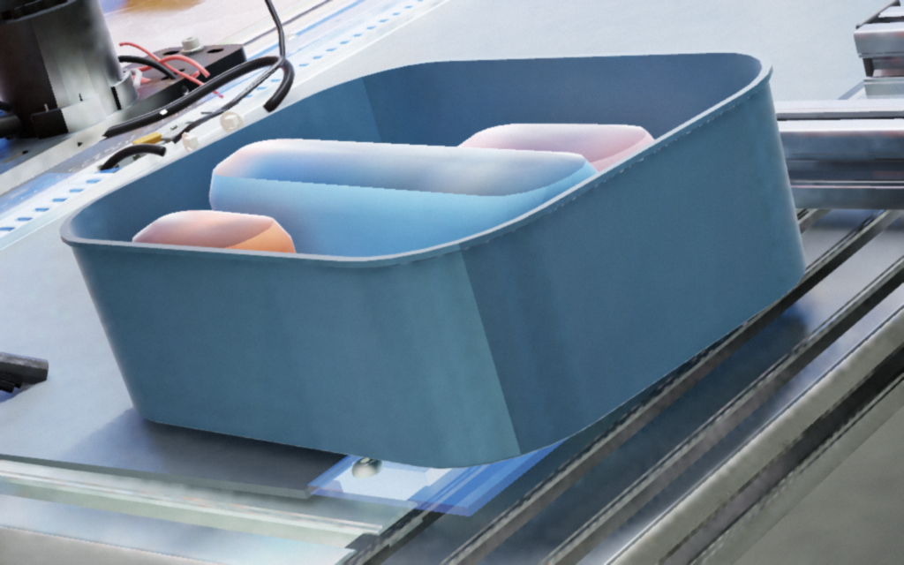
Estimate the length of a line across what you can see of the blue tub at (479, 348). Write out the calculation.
True size ≈ 22.8 cm
Edge pixels: (101, 323), (794, 203)
Size in the image = sqrt((794 - 101)^2 + (323 - 203)^2) = 703 px
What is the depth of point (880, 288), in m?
0.753
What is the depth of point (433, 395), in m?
0.654
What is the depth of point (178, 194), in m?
0.819
